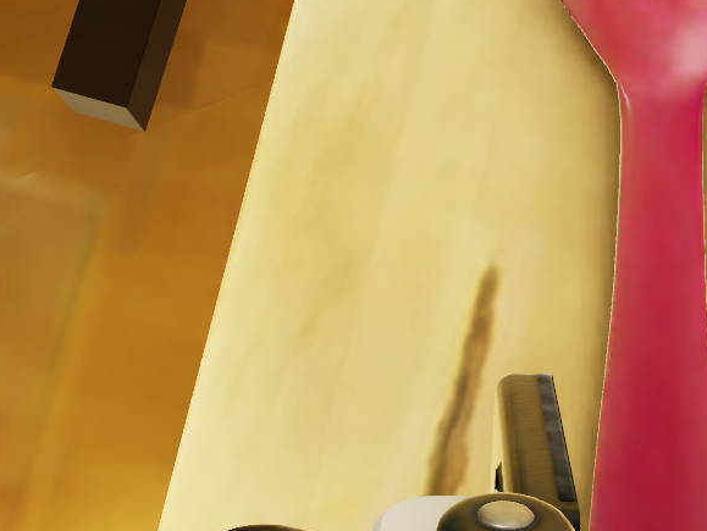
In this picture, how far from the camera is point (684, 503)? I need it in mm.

207 mm

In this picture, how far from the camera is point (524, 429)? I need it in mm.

148 mm

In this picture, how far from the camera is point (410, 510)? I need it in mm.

136 mm

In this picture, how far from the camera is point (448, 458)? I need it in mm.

216 mm

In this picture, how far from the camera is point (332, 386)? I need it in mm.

218 mm

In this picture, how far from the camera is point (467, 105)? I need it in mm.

224 mm

